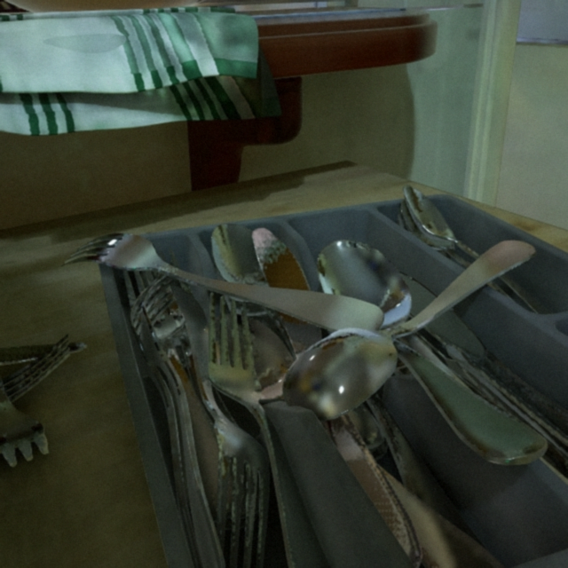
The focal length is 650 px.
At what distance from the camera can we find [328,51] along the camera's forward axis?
1.777ft

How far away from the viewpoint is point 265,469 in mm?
255

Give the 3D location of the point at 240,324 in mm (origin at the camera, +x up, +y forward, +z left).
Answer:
(-22, 351, 24)

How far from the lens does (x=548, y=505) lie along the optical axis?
0.678 ft

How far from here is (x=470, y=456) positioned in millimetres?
245

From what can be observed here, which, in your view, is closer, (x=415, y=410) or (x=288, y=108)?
(x=415, y=410)

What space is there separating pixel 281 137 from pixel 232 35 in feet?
0.392

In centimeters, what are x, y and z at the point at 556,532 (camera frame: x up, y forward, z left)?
(-7.8, 20.4, -8.6)

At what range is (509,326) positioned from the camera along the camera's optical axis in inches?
12.47

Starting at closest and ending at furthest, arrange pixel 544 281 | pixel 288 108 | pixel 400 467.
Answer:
1. pixel 400 467
2. pixel 544 281
3. pixel 288 108

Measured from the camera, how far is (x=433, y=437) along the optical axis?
0.269 m

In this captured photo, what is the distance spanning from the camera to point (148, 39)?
0.449 meters

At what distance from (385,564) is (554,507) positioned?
0.061 meters

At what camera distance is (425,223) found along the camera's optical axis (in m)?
0.442

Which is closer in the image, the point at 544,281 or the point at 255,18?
the point at 544,281

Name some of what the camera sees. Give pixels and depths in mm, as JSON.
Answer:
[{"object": "striped dish towel", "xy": [145, 46], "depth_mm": 446}, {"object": "utensil", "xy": [289, 506], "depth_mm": 236}, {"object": "silver spoon", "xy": [339, 361], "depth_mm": 264}, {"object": "teaspoon", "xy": [429, 213], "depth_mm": 449}]

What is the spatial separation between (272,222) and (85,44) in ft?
0.560

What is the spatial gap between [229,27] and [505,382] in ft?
1.025
